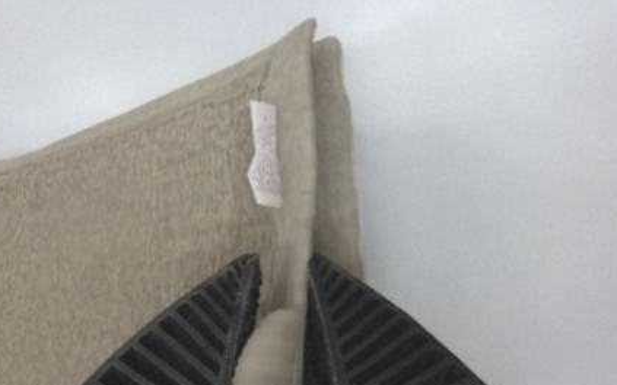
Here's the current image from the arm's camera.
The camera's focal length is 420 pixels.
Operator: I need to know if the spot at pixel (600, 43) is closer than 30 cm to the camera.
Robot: Yes
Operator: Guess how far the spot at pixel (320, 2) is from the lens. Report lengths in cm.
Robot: Maybe 20 cm.
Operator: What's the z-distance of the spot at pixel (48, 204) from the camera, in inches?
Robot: Its depth is about 7 in.
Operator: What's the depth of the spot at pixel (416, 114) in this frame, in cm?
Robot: 17 cm from the camera.
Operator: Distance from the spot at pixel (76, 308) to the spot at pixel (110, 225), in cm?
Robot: About 3 cm, straight-line.
